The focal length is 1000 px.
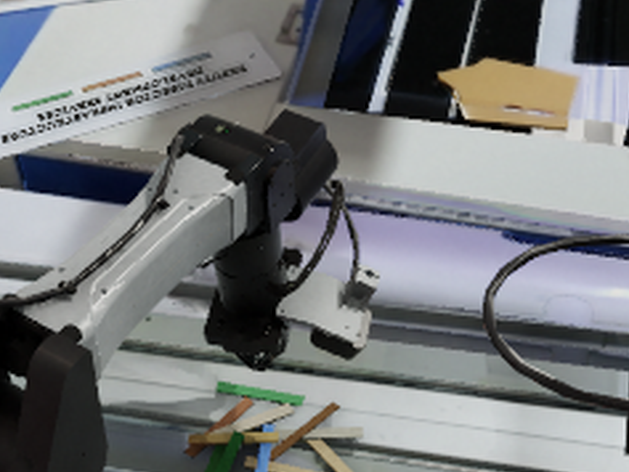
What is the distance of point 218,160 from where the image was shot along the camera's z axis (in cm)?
70.3

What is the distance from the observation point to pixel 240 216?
2.267 ft

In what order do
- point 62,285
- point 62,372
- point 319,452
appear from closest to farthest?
1. point 62,372
2. point 62,285
3. point 319,452

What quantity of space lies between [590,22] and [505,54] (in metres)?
0.189

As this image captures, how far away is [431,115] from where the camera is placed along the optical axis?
5.804ft

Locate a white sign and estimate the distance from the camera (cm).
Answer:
[184,80], 137.2 cm

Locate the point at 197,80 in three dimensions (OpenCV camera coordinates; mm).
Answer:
(-162, -210, 1371)

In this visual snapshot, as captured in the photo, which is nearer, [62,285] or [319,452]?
[62,285]

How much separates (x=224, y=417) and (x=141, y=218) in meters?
0.357

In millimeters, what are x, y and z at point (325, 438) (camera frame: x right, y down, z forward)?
(8, 187, 921)

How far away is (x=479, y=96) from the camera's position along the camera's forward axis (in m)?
1.774

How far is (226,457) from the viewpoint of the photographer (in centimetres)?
89.7

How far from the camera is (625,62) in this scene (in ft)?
6.137

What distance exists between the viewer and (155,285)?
25.03 inches

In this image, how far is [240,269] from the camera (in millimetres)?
780

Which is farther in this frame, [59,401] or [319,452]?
[319,452]

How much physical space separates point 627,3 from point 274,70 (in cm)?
90.5

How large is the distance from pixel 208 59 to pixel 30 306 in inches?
34.40
